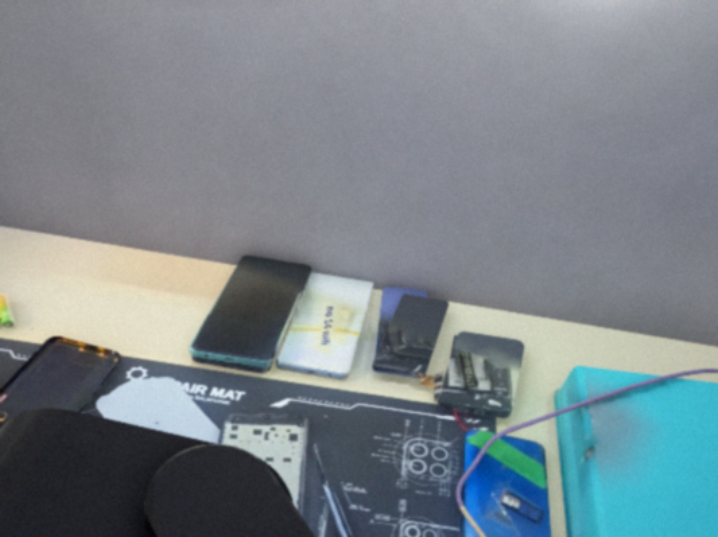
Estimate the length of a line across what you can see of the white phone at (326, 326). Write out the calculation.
Real size ≈ 7.3 cm
Edge pixels: (293, 317), (359, 335)
Size in pixels = √((359 − 293)² + (335 − 317)²) = 68 px
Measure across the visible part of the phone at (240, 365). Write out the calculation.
Real size ≈ 7.4 cm
Edge pixels: (194, 360), (270, 369)
Size in pixels = √((270 − 194)² + (369 − 360)²) = 77 px
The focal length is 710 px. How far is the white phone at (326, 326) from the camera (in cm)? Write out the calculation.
Distance from the camera = focal length × real size / size in pixels = 710 × 7.3 / 68 = 76.2 cm
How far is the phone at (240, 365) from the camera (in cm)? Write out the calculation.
Distance from the camera = focal length × real size / size in pixels = 710 × 7.4 / 77 = 68.2 cm
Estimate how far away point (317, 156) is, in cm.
73.7
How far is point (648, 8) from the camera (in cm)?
62.6
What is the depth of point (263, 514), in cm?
23.5
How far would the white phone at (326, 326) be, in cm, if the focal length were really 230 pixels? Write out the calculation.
Distance from the camera = focal length × real size / size in pixels = 230 × 7.3 / 68 = 24.7 cm
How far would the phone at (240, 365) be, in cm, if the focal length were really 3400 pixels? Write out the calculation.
Distance from the camera = focal length × real size / size in pixels = 3400 × 7.4 / 77 = 326.8 cm
